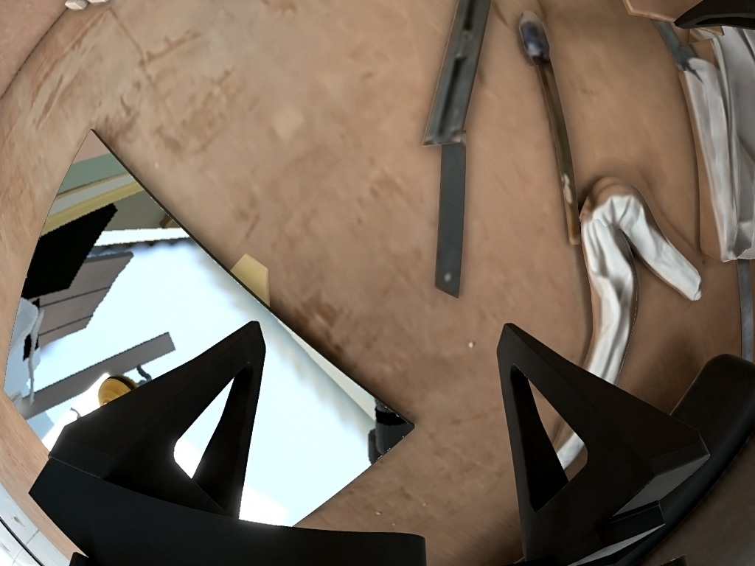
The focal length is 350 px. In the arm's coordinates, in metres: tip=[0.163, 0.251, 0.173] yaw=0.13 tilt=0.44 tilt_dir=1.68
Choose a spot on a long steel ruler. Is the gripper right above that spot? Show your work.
Long steel ruler: at (747, 309)
Spot straight below the gripper: (379, 287)
Offset right in the picture ≈ 0.397 m
Offset up in the picture ≈ -0.024 m
Picture right, in the arm's axes = (cos(yaw), sin(yaw)) = (cos(0.13), sin(0.13)) = (0.992, 0.130)
Picture up, in the arm's axes = (-sin(yaw), cos(yaw)) = (-0.130, 0.992)
Move = offset right × picture right + offset up × picture up = 0.397 × (0.992, 0.130) + (-0.024) × (-0.130, 0.992) = (0.397, 0.028) m
New position = tip + move = (0.163, 0.251) + (0.397, 0.028) = (0.560, 0.279) m
Distance to move = √(0.397² + 0.028²) = 0.398 m
Lined up (within 0.02 m)? 0.398 ≥ 0.02, so no
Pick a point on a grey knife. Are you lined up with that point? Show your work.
Grey knife: at (464, 36)
Spot straight below the gripper: (379, 287)
Offset right in the picture ≈ 0.055 m
Offset up in the picture ≈ 0.166 m
Picture right, in the arm's axes = (cos(yaw), sin(yaw)) = (cos(0.13), sin(0.13)) = (0.992, 0.130)
Picture up, in the arm's axes = (-sin(yaw), cos(yaw)) = (-0.130, 0.992)
Move = offset right × picture right + offset up × picture up = 0.055 × (0.992, 0.130) + 0.166 × (-0.130, 0.992) = (0.033, 0.172) m
New position = tip + move = (0.163, 0.251) + (0.033, 0.172) = (0.196, 0.423) m
Distance to move = √(0.033² + 0.172²) = 0.175 m
Lined up (within 0.02 m)? 0.175 ≥ 0.02, so no
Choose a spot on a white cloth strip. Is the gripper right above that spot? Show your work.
White cloth strip: at (615, 198)
Spot straight below the gripper: (379, 287)
Offset right in the picture ≈ 0.155 m
Offset up in the picture ≈ 0.062 m
Picture right, in the arm's axes = (cos(yaw), sin(yaw)) = (cos(0.13), sin(0.13)) = (0.992, 0.130)
Picture up, in the arm's axes = (-sin(yaw), cos(yaw)) = (-0.130, 0.992)
Move = offset right × picture right + offset up × picture up = 0.155 × (0.992, 0.130) + 0.062 × (-0.130, 0.992) = (0.146, 0.082) m
New position = tip + move = (0.163, 0.251) + (0.146, 0.082) = (0.309, 0.333) m
Distance to move = √(0.146² + 0.082²) = 0.167 m
Lined up (within 0.02 m)? 0.167 ≥ 0.02, so no
